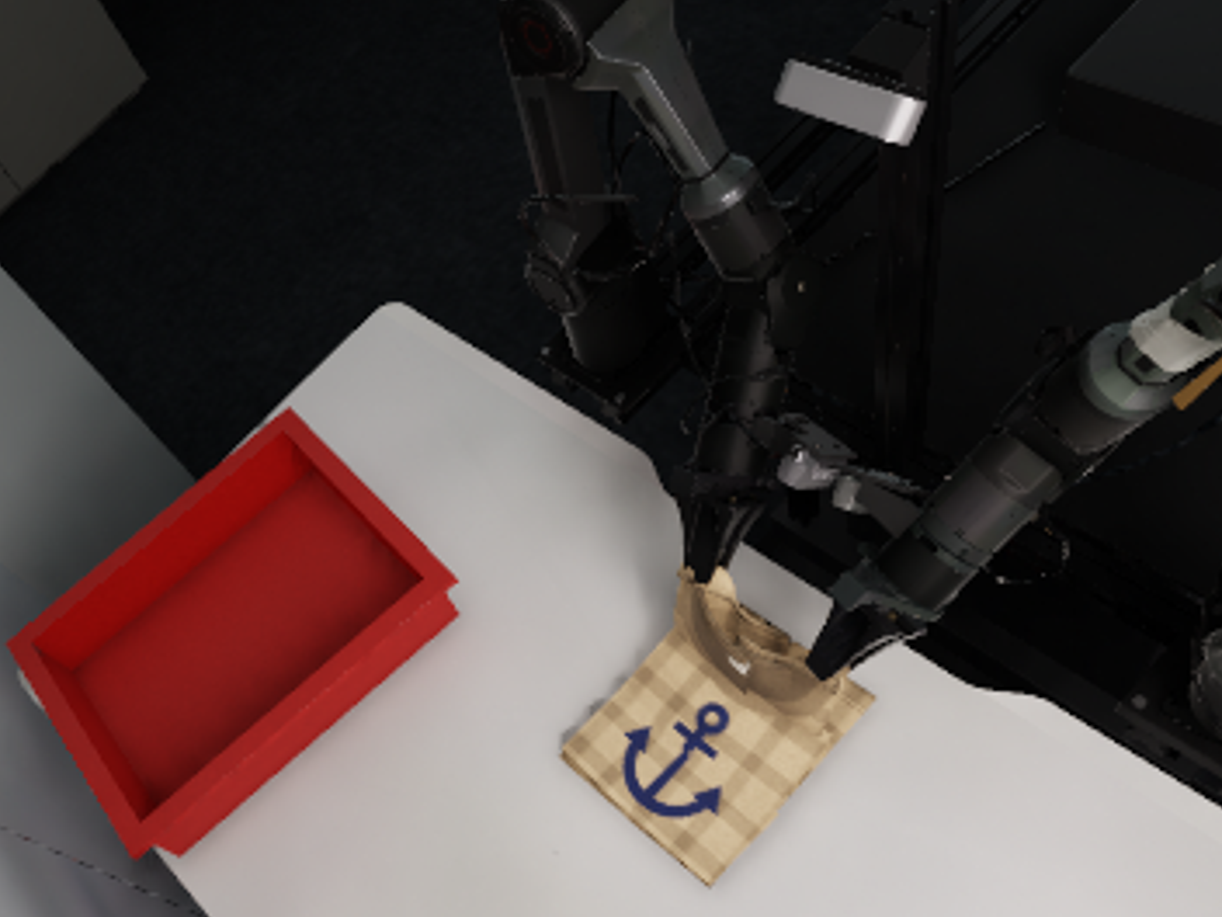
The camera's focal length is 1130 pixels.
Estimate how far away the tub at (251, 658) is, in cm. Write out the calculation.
Physical size ≈ 37.9 cm
Edges: (76, 764), (381, 500)
Size in the image = √((381 - 76)² + (764 - 500)²) = 403 px
Depth = focal length × physical size / size in the image = 1130 × 37.9 / 403 = 106.3 cm
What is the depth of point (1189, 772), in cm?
128.5
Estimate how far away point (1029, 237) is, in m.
1.065
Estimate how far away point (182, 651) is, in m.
1.165
